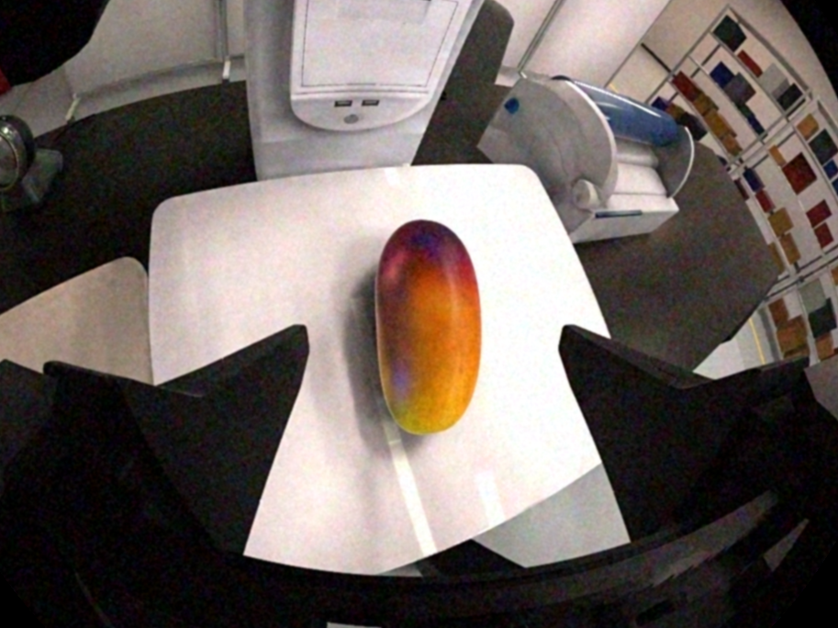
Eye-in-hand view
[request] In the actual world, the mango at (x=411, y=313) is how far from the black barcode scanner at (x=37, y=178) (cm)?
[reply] 50.4 centimeters
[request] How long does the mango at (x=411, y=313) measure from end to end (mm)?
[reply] 123 millimeters
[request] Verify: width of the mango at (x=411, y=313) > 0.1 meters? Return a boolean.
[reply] false
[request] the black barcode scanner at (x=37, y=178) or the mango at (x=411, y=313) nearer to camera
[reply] the mango
